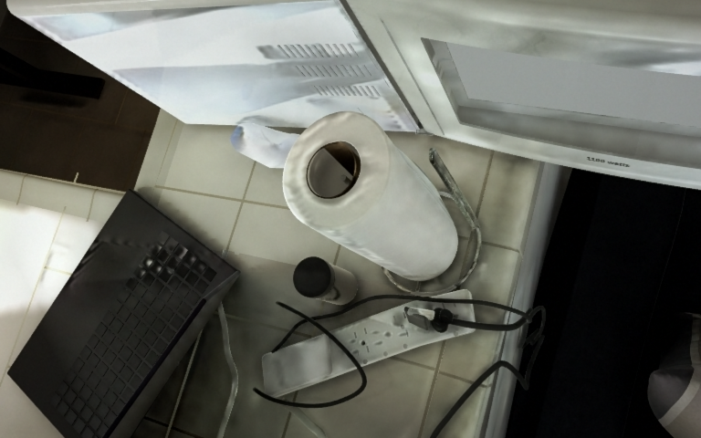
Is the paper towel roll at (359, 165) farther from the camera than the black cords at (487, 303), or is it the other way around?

Comparing the black cords at (487, 303) and the paper towel roll at (359, 165), the more distant object is the black cords.

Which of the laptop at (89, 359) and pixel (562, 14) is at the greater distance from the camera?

Checking the laptop at (89, 359) against pixel (562, 14), the farther from the camera turns out to be the laptop at (89, 359).

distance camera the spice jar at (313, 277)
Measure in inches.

Relative to the camera, the spice jar at (313, 277) sits at a depth of 24.4 inches.

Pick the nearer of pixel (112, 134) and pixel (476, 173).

Of pixel (112, 134) and pixel (476, 173), nearest the camera position is pixel (476, 173).

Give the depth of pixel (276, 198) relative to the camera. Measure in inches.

From where the picture was taken, pixel (276, 198) is about 30.2 inches away.

